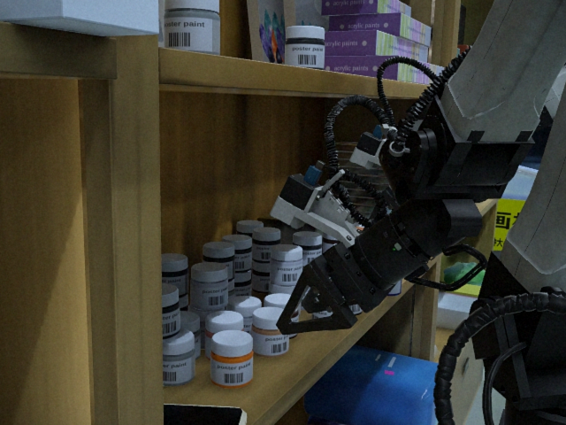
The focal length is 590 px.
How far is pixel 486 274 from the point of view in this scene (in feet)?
1.313

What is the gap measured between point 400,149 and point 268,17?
62.8 centimetres

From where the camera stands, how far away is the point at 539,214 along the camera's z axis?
13.86 inches

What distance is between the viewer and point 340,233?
1.814 ft

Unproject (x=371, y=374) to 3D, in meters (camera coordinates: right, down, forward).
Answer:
(0.189, 0.343, 1.261)

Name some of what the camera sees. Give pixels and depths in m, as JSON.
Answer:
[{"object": "paint jar", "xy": [200, 299], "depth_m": 0.745}]

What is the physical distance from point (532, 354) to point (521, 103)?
175 mm

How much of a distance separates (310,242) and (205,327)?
267 mm

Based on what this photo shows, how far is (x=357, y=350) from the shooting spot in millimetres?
1380

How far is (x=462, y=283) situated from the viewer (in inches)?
20.41

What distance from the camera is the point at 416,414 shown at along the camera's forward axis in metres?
1.191

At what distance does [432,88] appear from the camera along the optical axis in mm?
467

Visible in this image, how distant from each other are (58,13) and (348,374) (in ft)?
3.610

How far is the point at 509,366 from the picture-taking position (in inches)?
14.22

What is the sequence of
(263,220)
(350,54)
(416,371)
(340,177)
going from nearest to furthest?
1. (340,177)
2. (350,54)
3. (263,220)
4. (416,371)

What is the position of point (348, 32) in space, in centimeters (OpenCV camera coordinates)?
(10.8, -29.9, 98.5)

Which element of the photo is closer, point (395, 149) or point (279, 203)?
point (395, 149)

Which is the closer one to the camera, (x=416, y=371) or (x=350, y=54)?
(x=350, y=54)
